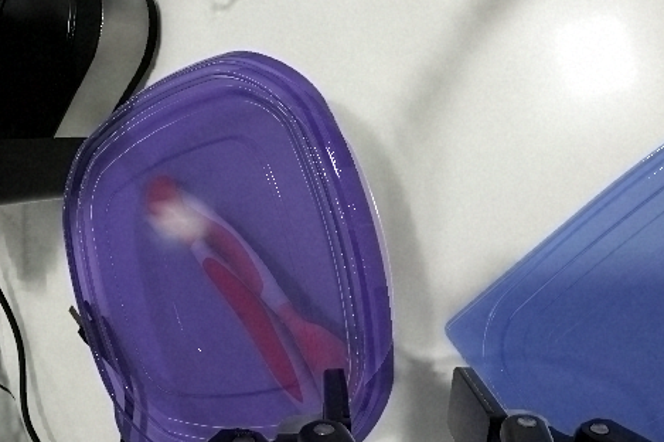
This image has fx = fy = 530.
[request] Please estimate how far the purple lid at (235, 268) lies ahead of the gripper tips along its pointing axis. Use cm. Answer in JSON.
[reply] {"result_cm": 5.0}
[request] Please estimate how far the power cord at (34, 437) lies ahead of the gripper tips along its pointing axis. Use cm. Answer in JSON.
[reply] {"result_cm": 22.1}
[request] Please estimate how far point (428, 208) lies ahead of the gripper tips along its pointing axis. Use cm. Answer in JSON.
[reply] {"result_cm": 6.5}
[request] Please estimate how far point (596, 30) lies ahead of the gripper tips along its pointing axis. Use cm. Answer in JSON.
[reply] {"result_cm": 2.9}
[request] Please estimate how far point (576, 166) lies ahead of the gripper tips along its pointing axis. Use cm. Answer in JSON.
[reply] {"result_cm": 3.3}
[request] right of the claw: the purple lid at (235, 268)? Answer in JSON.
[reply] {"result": false}
